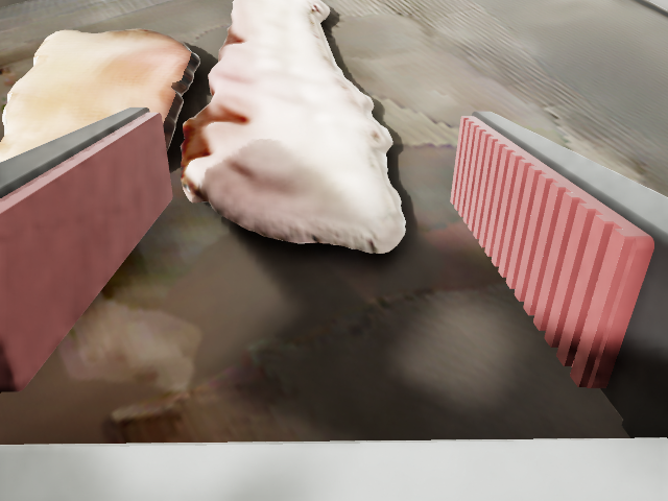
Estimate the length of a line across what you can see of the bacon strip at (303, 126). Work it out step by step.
True span ≈ 6.1 cm
Opposite edges: (182, 126), (383, 126)
Apparent span = 383 - 182 = 201 px
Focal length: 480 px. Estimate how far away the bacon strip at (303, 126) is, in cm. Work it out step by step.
Distance = focal length * true span / apparent span = 480 * 6.1 / 201 = 14.6 cm
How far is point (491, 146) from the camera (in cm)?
9.4
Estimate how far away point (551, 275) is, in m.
0.069
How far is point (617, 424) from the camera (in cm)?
10.5
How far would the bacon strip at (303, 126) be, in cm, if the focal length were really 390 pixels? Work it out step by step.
Distance = focal length * true span / apparent span = 390 * 6.1 / 201 = 11.8 cm
